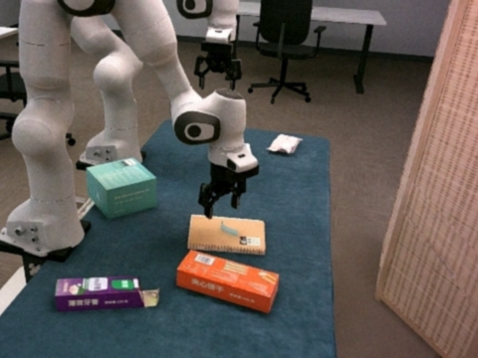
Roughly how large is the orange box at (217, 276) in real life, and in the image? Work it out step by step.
True size ~ 23.4 cm
Endpoints: (179, 265), (275, 294)
Size in the image = sqrt((275 - 179)**2 + (294 - 265)**2) = 100 px
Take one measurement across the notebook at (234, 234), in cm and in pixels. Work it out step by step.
True size ~ 21.0 cm
Endpoints: (189, 231), (264, 237)
Size in the image = sqrt((264 - 189)**2 + (237 - 231)**2) = 75 px
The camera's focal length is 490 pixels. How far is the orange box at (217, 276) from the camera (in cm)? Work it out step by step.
Depth = focal length * true size / size in the image = 490 * 23.4 / 100 = 114.7 cm
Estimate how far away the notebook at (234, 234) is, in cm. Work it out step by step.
Depth = focal length * true size / size in the image = 490 * 21.0 / 75 = 137.2 cm
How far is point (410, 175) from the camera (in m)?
1.944
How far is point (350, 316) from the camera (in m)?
2.156
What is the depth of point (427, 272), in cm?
194.6
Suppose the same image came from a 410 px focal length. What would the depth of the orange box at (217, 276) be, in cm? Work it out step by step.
Depth = focal length * true size / size in the image = 410 * 23.4 / 100 = 95.9 cm
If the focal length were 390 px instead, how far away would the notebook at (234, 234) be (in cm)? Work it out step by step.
Depth = focal length * true size / size in the image = 390 * 21.0 / 75 = 109.2 cm
